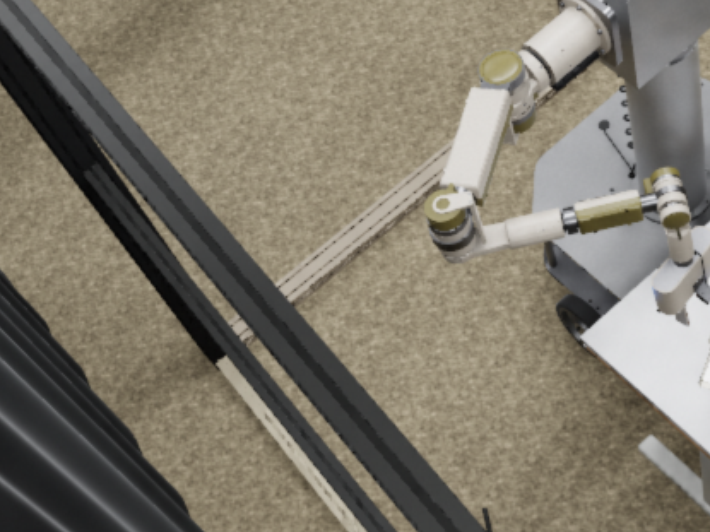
1. How far off is the spot at pixel (662, 127) from whoever took this picture? [metres] No need to be exact.
3.0m
2. How far off is the spot at pixel (283, 154) from whoever took this picture? [metres] No need to be exact.
4.1m
3. How far off is the spot at pixel (599, 147) from whoever took this picture? [metres] No need to be exact.
3.4m
4. How far off is the spot at pixel (666, 125) from whoever took this picture? [metres] No need to be exact.
3.0m
5. How far off is the spot at pixel (226, 252) from whoever took this picture? [metres] No need to be exact.
1.3m
